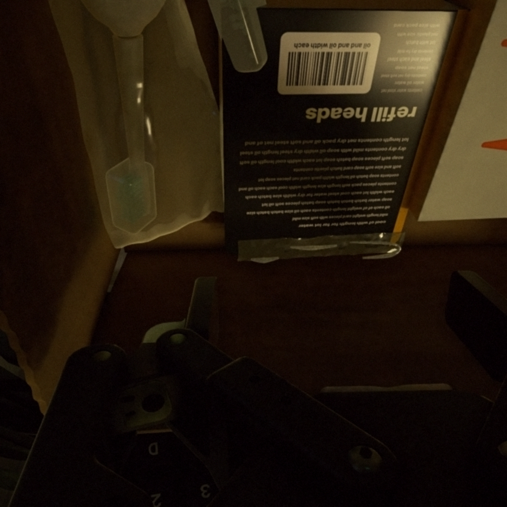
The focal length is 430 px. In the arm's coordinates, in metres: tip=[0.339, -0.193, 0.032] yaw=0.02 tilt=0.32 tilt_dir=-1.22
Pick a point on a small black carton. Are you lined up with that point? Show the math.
Small black carton: pixel (343, 174)
Going straight down, the gripper lands at: (307, 235)
Gap right in the image ≈ 0.013 m
Gap up in the image ≈ 0.030 m
Image right, in the arm's axes = (cos(yaw), sin(yaw)) = (cos(0.02), sin(0.02)) = (1.000, 0.020)
Image up, in the arm's axes = (-sin(yaw), cos(yaw)) = (-0.020, 1.000)
Move = gap right * image right + gap up * image up = 0.013 * (1.000, 0.020) + 0.030 * (-0.020, 1.000) = (0.012, 0.030) m
Goal = tip + move = (0.339, -0.193) + (0.012, 0.030) = (0.351, -0.163) m
Length of the move = sqrt(0.012^2 + 0.030^2) = 0.032 m
Lined up (within 0.02 m)? 0.032 >= 0.02, so no
